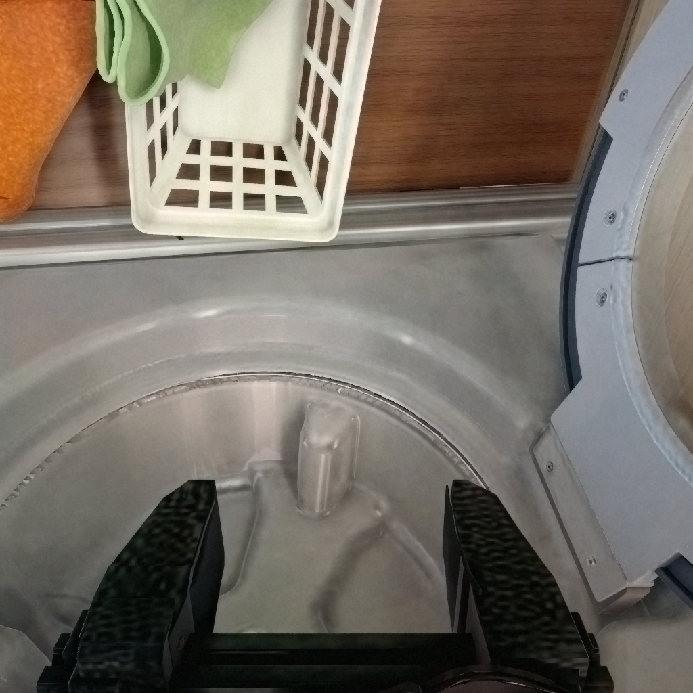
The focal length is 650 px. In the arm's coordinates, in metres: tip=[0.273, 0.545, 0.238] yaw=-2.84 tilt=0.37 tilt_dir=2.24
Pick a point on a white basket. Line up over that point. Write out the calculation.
White basket: at (256, 101)
Where the gripper would land: (273, 90)
Gap right in the picture: about -0.009 m
Gap up in the picture: about -0.006 m
Picture right, in the arm's axes = (cos(yaw), sin(yaw)) = (cos(-2.84), sin(-2.84)) = (-0.955, -0.297)
Picture up, in the arm's axes = (-sin(yaw), cos(yaw)) = (0.297, -0.955)
Move = gap right * picture right + gap up * picture up = -0.009 * (-0.955, -0.297) + (-0.006) * (0.297, -0.955) = (0.007, 0.008) m
Goal = tip + move = (0.273, 0.545) + (0.007, 0.008) = (0.280, 0.553) m
Length of the move = sqrt(0.007^2 + 0.008^2) = 0.011 m
Lined up already (within 0.02 m)? 0.011 < 0.02, so yes
